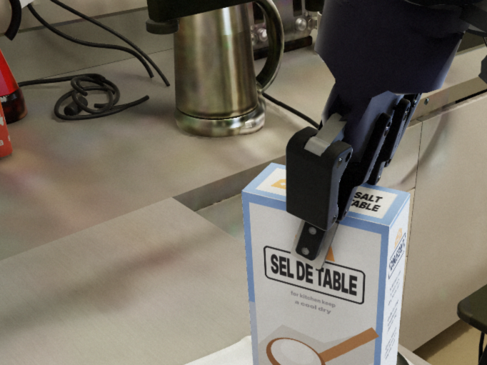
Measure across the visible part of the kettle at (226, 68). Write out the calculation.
True span ≈ 19.2 cm
Edges: (174, 68), (279, 68)
Apparent span = 279 − 174 = 105 px
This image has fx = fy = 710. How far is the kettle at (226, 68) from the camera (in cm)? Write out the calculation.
Depth = focal length × true span / apparent span = 710 × 19.2 / 105 = 129.8 cm
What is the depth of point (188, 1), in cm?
73.2
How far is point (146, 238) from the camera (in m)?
1.000
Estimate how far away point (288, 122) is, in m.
1.352
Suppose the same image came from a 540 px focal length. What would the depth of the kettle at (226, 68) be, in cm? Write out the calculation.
Depth = focal length × true span / apparent span = 540 × 19.2 / 105 = 98.7 cm
